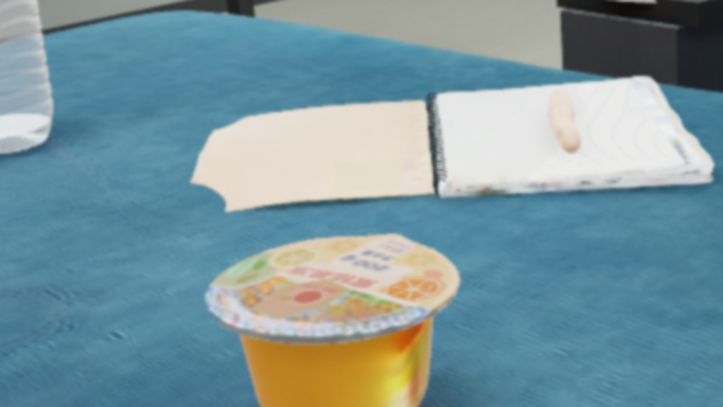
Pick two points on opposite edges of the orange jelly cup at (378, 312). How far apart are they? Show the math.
Actual span: about 8.3 cm
Edge pixels: (252, 381), (457, 270)
Apparent span = sqrt((457 - 252)^2 + (381 - 270)^2) = 233 px
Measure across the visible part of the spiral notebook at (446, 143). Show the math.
Actual span: about 29.8 cm
Edge pixels: (198, 158), (684, 129)
Apparent span = sqrt((684 - 198)^2 + (158 - 129)^2) = 487 px
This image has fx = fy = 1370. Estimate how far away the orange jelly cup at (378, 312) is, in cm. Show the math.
Depth = focal length * actual span / apparent span = 1370 * 8.3 / 233 = 48.8 cm
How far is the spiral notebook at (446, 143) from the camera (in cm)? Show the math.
Depth = focal length * actual span / apparent span = 1370 * 29.8 / 487 = 83.8 cm
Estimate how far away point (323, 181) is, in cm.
79.0
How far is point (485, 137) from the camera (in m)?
0.838
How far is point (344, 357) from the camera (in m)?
0.466
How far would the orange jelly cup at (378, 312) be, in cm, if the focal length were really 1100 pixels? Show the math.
Depth = focal length * actual span / apparent span = 1100 * 8.3 / 233 = 39.2 cm
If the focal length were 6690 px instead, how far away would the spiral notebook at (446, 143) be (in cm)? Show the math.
Depth = focal length * actual span / apparent span = 6690 * 29.8 / 487 = 409.4 cm
